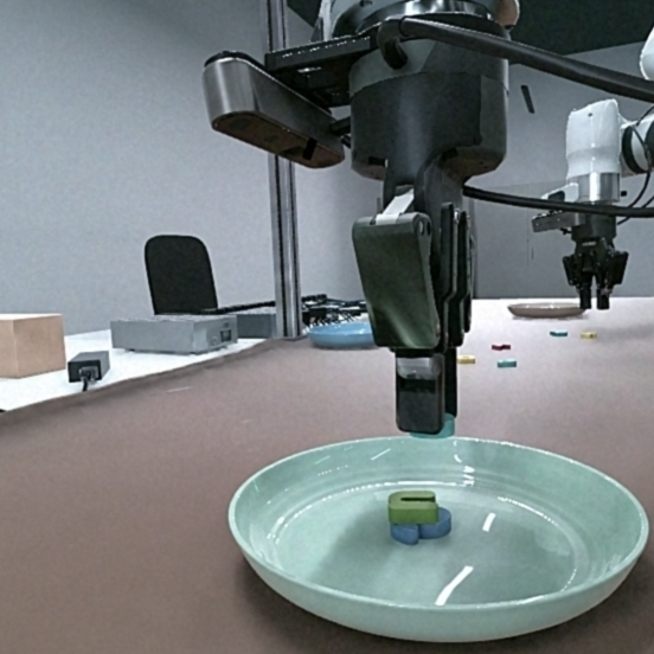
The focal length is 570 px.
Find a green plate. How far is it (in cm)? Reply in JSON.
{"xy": [529, 544], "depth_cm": 27.8}
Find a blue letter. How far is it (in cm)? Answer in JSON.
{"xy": [411, 537], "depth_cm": 27.9}
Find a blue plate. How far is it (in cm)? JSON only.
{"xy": [338, 332], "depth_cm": 117.8}
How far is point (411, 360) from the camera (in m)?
0.256
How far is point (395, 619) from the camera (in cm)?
19.7
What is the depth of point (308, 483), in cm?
35.0
